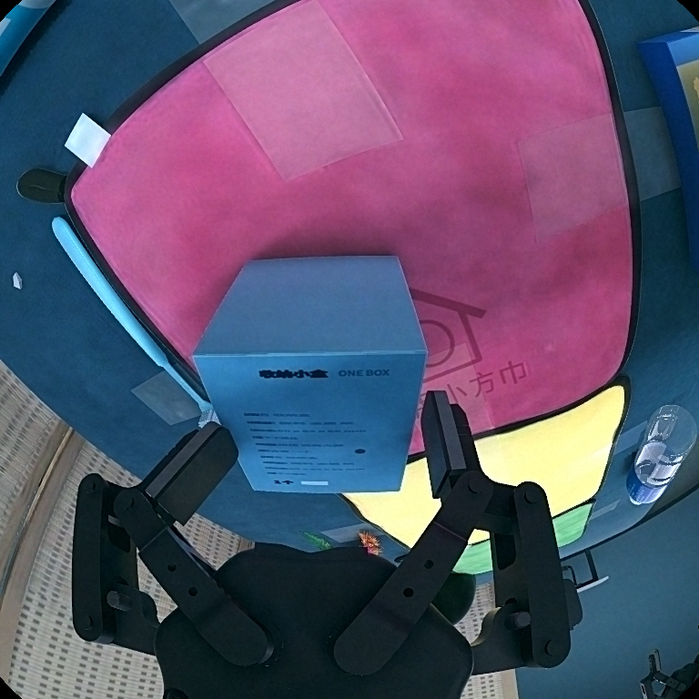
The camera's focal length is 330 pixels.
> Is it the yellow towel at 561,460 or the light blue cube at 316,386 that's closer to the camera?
The light blue cube.
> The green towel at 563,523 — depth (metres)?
Around 0.417 m.
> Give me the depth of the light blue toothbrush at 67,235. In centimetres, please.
Around 12.8 cm.
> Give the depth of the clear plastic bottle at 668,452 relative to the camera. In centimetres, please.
Around 20.5 cm.
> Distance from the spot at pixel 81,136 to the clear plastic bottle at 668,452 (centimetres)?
Around 50.0 cm.
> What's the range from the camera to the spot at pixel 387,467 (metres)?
Around 0.130 m.
